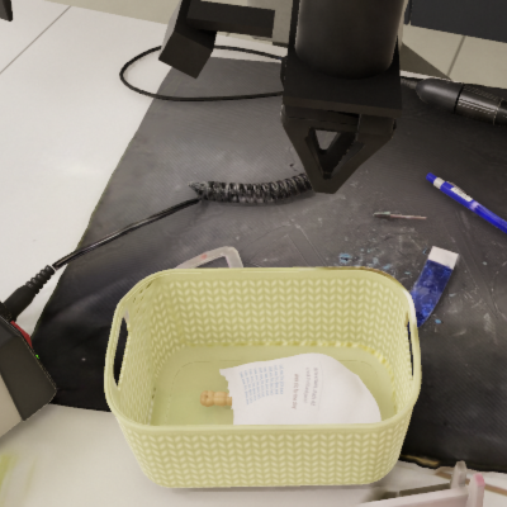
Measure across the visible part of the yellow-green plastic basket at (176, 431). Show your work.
Real size ≈ 18.2 cm
Edge pixels: (104, 379), (420, 374)
Apparent size = √((420 - 104)² + (379 - 374)²) = 316 px
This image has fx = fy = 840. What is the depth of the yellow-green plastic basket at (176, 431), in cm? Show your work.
Distance from the camera = focal length · real size / apparent size = 840 · 18.2 / 316 = 48.4 cm
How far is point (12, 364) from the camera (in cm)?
50.5
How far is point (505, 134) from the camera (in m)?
0.750
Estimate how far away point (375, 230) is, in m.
0.668
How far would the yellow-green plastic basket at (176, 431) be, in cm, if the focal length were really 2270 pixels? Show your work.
Distance from the camera = focal length · real size / apparent size = 2270 · 18.2 / 316 = 130.7 cm
